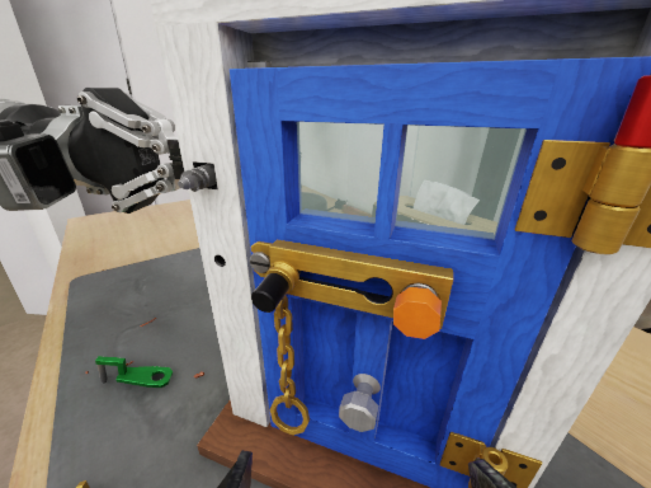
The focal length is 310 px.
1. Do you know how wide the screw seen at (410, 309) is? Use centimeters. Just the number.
2
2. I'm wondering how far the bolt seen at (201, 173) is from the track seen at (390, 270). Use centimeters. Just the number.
11
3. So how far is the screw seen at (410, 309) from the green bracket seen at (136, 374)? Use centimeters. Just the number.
32
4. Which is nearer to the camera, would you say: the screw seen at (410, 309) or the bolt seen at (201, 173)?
screw
